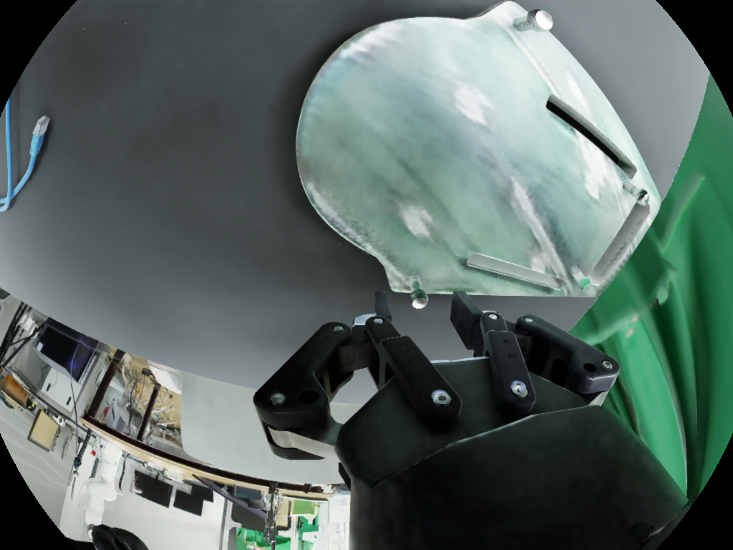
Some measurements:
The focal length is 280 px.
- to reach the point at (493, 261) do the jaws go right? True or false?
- True.
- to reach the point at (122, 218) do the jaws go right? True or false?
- False.
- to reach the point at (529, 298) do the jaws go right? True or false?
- True.
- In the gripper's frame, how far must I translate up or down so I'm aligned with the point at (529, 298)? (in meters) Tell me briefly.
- Go 0.019 m down.
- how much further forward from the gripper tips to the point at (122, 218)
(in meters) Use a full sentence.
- The fingertips would draw even with the point at (122, 218) after a forward move of 0.006 m.
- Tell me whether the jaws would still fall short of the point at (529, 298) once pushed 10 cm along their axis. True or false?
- False.
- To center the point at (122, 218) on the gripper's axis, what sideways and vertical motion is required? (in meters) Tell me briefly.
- The gripper should go 0.229 m left and 0.066 m up.
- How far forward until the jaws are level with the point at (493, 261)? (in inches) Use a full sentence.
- The axial distance from the jaws to the point at (493, 261) is 0.9 in.
